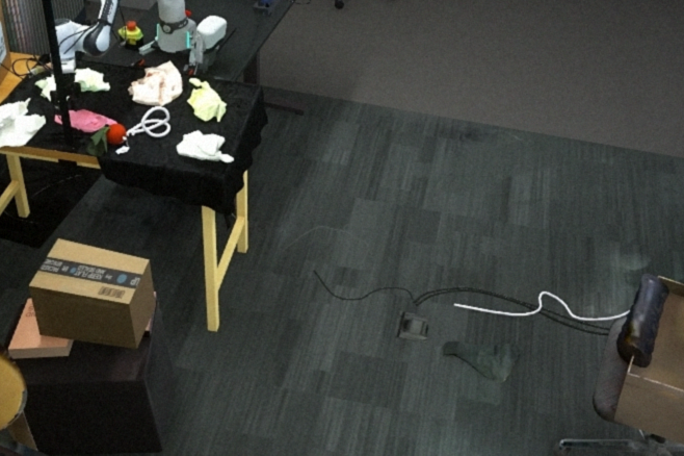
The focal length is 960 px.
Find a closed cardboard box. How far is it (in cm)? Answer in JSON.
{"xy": [66, 288], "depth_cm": 311.0}
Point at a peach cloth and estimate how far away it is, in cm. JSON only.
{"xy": [157, 90], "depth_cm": 377.7}
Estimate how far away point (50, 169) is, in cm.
483.7
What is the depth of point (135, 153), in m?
3.556
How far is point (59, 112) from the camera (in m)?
3.579
